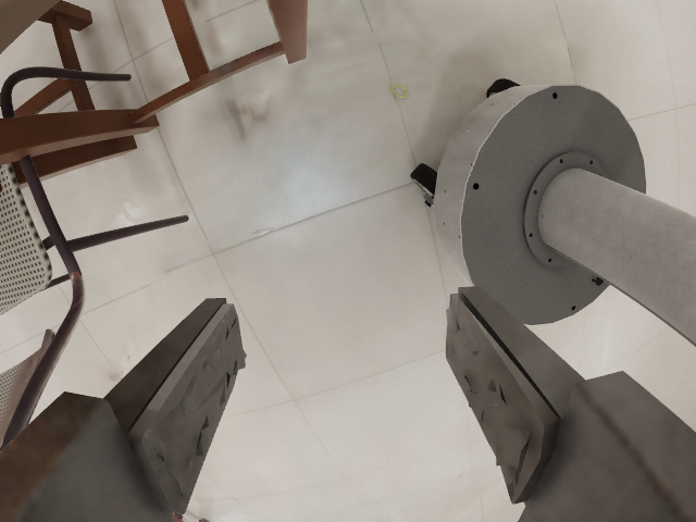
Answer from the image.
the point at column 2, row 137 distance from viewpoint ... 0.27 m
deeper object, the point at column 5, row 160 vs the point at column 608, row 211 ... the point at column 608, row 211
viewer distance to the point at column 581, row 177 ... 0.54 m
